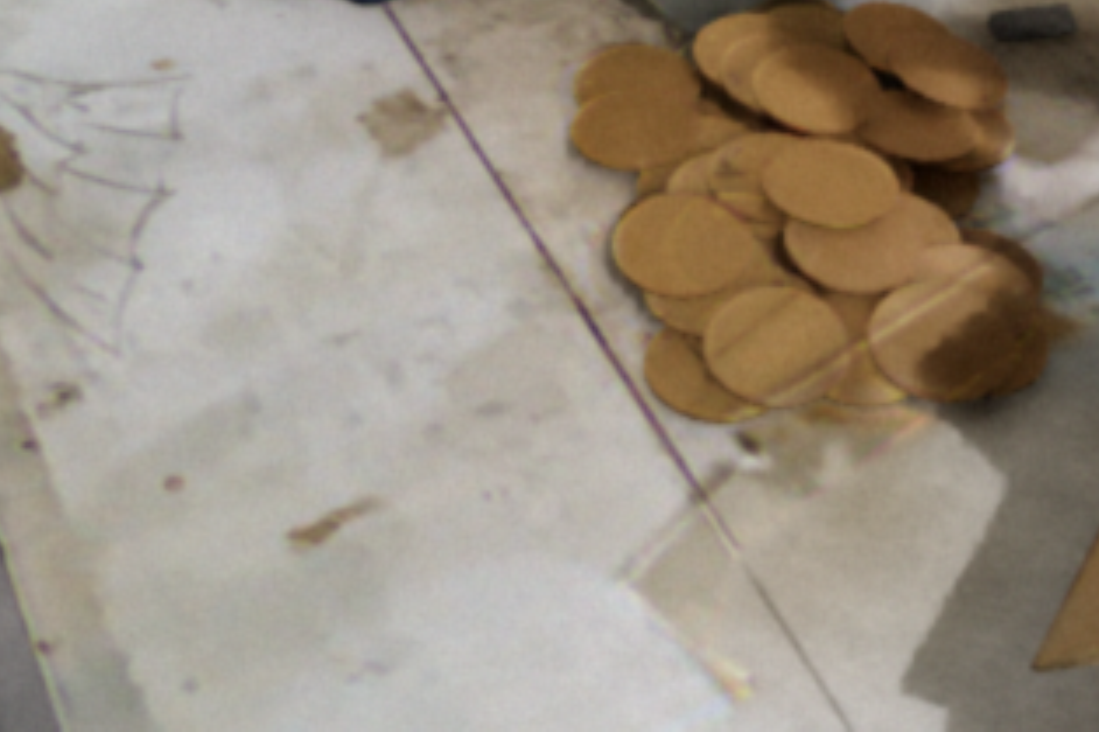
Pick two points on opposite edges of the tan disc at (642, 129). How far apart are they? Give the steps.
Real size ≈ 5.5 cm
Edge pixels: (571, 129), (699, 129)
Size in pixels = 699 - 571 = 128 px
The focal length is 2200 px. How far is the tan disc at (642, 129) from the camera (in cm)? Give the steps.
Depth = focal length * real size / size in pixels = 2200 * 5.5 / 128 = 94.5 cm
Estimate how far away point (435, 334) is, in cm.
85.9
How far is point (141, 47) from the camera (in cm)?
99.5
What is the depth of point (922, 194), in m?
0.931
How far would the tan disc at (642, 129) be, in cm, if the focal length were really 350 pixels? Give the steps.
Depth = focal length * real size / size in pixels = 350 * 5.5 / 128 = 15.0 cm
